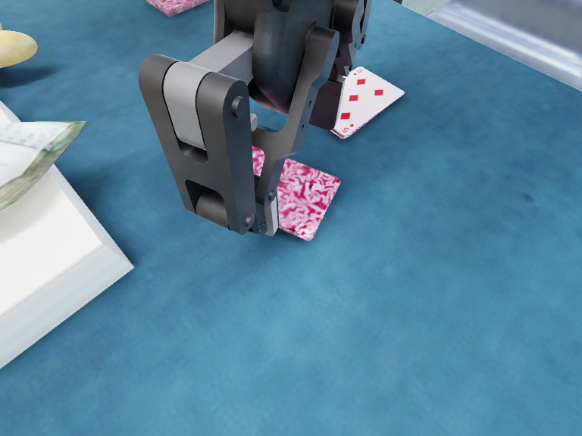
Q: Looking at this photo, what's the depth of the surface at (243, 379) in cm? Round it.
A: 16cm.
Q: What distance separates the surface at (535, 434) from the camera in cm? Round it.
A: 15cm.
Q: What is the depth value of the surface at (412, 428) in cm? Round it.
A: 15cm.
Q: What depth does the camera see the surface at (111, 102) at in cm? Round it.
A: 27cm.
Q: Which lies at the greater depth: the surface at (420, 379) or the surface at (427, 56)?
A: The surface at (427, 56).
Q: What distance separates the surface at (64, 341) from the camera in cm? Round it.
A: 17cm.
